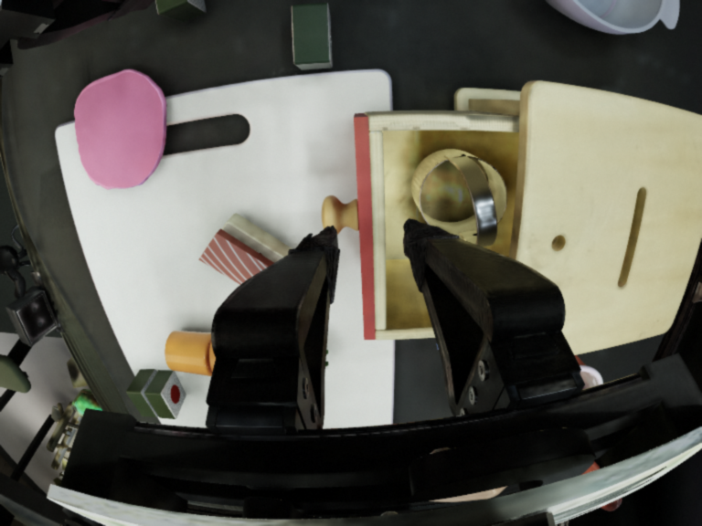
the pink slab at (124, 152) depth along approach from the fingertips (cm): 10.7
the toy salmon sushi at (219, 251) left/right of gripper: left
fingertip plane to the dark green block at (307, 36) (cm): 9.5
the toy sushi block at (261, 246) forward separation from the gripper tips along the gripper's axis (cm): 7.2
gripper tip distance to the spot at pixel (165, 397) (cm): 27.2
the toy sushi block at (261, 246) left-right relation to gripper: left
